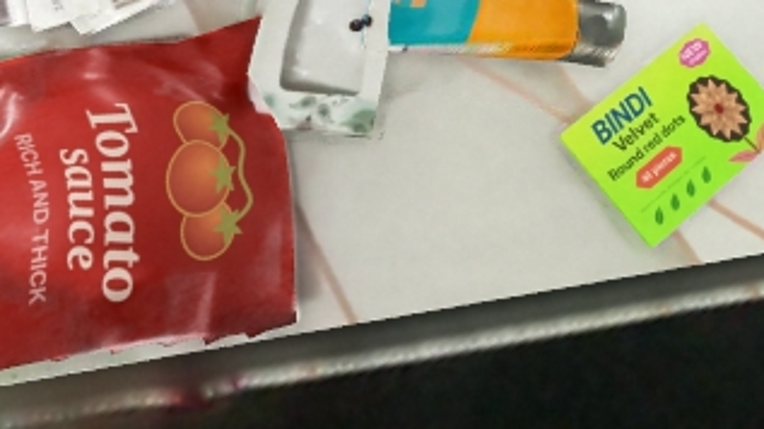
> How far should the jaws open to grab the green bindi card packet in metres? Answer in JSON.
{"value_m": 0.079}
